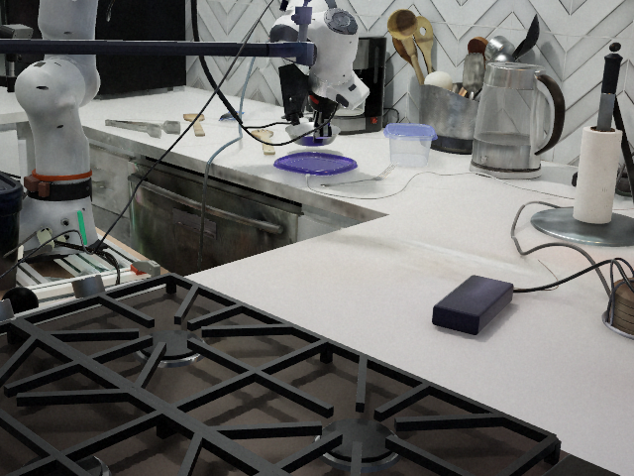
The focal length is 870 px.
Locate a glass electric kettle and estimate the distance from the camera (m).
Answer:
(507, 129), 1.856 m

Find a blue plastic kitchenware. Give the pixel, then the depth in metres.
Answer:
(403, 128), 2.036 metres

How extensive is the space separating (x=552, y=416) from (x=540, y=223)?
68.3cm

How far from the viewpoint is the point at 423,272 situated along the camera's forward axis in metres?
1.32

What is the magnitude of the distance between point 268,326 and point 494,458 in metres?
0.32

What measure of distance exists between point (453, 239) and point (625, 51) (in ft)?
2.36

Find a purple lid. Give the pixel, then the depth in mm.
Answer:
[344, 164], 1968 mm

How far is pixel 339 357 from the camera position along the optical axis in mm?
1023

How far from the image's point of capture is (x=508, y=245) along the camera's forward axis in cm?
145.9

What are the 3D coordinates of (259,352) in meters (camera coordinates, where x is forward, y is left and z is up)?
(1.028, 0.069, -0.136)

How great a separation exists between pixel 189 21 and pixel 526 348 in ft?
6.98

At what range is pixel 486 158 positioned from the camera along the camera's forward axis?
6.220ft

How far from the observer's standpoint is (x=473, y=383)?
0.98 metres

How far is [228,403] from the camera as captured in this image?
35.88 inches

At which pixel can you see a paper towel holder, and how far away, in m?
(623, 230), 1.513 m

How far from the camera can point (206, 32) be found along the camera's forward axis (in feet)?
9.35

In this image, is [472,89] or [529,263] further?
[472,89]

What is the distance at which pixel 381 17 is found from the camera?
2.33 m

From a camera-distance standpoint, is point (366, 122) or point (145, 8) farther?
point (145, 8)

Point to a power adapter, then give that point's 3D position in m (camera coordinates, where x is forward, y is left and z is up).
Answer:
(488, 297), at (1.156, -0.229, -0.080)

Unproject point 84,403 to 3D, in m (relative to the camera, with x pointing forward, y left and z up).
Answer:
(0.865, 0.232, -0.165)

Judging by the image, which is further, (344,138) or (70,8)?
(344,138)
